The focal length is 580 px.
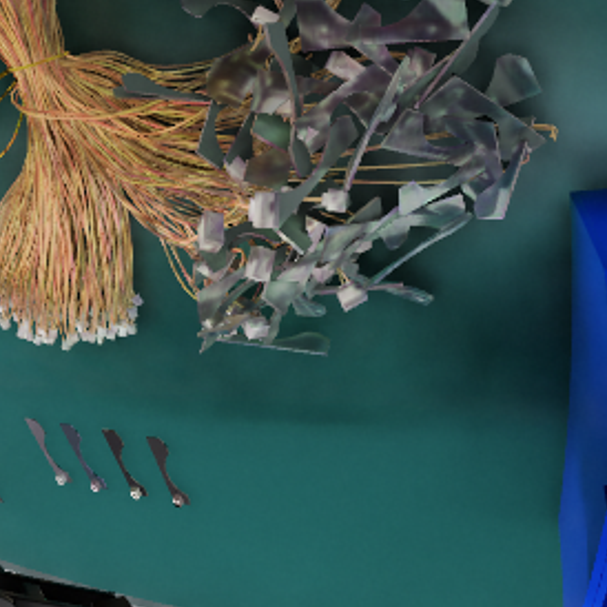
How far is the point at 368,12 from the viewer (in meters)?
0.14

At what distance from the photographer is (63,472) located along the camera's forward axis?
342 mm

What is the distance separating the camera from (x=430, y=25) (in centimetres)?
14.3

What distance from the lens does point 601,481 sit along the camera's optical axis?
153 mm

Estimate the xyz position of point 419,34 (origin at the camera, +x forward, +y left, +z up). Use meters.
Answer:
(0.144, -0.032, 0.073)

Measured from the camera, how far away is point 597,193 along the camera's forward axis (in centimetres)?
17.4

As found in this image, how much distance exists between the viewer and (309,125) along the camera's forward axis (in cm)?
14.3

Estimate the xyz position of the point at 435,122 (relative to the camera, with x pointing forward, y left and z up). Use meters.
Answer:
(0.176, -0.042, 0.057)

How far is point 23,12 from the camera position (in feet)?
0.50

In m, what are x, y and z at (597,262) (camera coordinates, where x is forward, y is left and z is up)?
(0.147, -0.081, 0.012)

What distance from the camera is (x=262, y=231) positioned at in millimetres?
164

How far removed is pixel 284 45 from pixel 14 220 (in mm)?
137

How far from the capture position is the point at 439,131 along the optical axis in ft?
0.58
